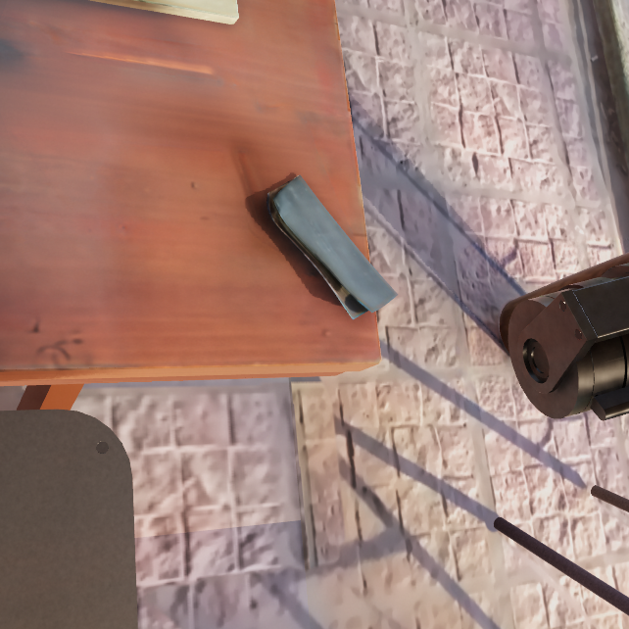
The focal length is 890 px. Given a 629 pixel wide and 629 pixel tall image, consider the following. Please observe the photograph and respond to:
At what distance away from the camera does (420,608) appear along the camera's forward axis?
1563 millimetres

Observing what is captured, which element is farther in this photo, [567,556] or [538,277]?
[538,277]

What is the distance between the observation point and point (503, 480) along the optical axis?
1.72 metres

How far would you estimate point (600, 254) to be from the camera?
6.610 ft

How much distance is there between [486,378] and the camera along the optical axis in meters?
1.76

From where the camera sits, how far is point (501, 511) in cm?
169.7

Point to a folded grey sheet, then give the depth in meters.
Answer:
(292,206), 0.712 meters

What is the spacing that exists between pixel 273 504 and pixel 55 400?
45.6 cm

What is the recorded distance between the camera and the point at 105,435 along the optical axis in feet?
3.12

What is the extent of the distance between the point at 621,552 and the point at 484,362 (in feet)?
1.59

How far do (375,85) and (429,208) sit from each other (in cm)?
28.1

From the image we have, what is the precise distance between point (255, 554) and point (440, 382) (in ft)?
1.61

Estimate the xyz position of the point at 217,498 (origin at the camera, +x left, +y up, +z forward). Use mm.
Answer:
(153, -289, 1439)

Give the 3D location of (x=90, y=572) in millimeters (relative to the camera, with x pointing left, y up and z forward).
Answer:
(221, -254, 912)

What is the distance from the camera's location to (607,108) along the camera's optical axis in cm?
216.8

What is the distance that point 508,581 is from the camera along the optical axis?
166.5 centimetres

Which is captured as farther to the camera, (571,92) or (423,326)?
(571,92)

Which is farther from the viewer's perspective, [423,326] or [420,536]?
[423,326]
